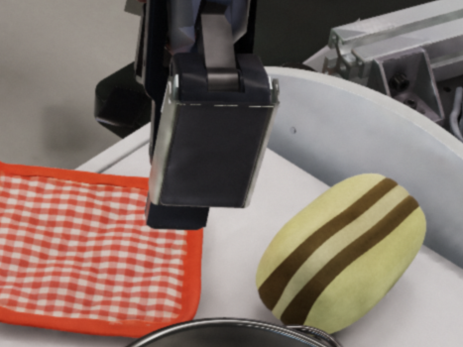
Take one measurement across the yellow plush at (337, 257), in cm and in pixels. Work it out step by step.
Physical size ≈ 8.4 cm
Opposite edges: (277, 318), (405, 189)
Size in the image = √((405 - 277)² + (318 - 189)²) = 182 px
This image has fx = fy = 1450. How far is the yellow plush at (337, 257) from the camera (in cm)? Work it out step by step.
Depth = focal length · physical size / size in the image = 1450 · 8.4 / 182 = 66.9 cm
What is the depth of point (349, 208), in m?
0.65
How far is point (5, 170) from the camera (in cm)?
70.6
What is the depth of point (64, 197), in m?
0.70
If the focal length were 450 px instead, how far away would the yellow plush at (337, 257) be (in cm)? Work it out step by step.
Depth = focal length · physical size / size in the image = 450 · 8.4 / 182 = 20.8 cm
